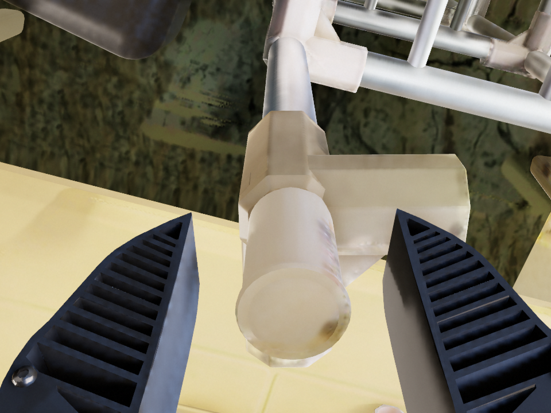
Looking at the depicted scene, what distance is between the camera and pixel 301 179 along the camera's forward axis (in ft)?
0.491

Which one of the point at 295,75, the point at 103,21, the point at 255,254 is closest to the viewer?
the point at 255,254

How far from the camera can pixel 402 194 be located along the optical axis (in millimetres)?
151

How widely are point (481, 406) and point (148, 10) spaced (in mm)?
812

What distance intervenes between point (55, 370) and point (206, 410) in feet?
1.079

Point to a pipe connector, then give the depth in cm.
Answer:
[342,207], 15.0 cm

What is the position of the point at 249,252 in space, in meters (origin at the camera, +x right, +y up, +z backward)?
(-0.005, -0.010, -0.131)

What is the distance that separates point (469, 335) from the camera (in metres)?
0.107

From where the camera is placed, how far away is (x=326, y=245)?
5.07 inches

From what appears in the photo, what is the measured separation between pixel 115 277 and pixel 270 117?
0.092 m

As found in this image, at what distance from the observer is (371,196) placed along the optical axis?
151 mm

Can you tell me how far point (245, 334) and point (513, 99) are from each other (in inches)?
11.23

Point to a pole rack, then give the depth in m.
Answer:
(317,51), 0.342 m

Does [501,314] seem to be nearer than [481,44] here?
Yes

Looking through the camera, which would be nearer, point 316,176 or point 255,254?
point 255,254

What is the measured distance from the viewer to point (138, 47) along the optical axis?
85.1 centimetres

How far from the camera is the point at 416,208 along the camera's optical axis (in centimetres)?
15.0

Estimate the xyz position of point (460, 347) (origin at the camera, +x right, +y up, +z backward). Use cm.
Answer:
(3.1, -2.4, -10.3)

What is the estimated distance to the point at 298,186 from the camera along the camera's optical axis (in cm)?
14.9
